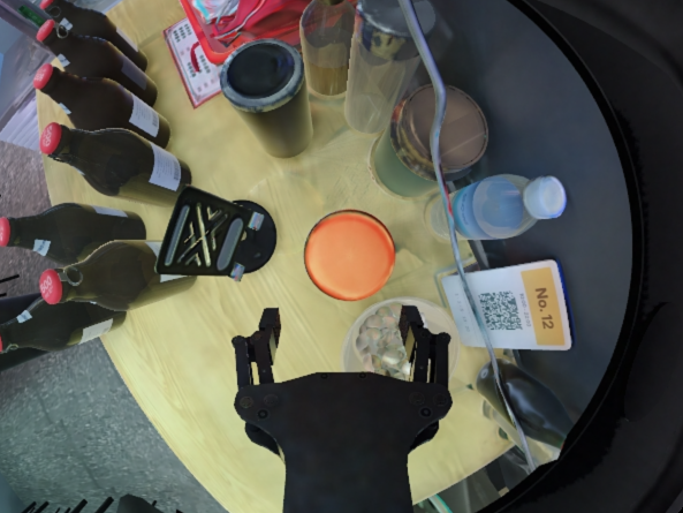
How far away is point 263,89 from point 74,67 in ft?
0.864

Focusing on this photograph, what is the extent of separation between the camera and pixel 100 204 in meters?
0.374

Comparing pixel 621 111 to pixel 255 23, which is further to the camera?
pixel 255 23

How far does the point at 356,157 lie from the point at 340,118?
0.201 ft

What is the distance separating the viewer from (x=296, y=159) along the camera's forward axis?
1.261 feet

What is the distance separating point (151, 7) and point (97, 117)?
0.377 meters

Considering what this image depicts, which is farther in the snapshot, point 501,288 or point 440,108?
point 501,288

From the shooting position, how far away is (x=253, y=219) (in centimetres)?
27.9

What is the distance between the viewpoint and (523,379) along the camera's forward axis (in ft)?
1.047

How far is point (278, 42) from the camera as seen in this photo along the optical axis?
21.6 cm

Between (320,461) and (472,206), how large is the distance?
0.808ft

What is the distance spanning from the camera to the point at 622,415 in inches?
0.39

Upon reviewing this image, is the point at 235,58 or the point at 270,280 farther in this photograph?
the point at 270,280

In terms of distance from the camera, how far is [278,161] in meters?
0.383

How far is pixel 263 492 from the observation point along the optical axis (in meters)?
0.405

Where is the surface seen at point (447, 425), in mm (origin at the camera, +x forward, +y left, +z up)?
(410, -171, -271)

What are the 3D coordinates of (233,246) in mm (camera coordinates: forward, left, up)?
(273, 103, 10)
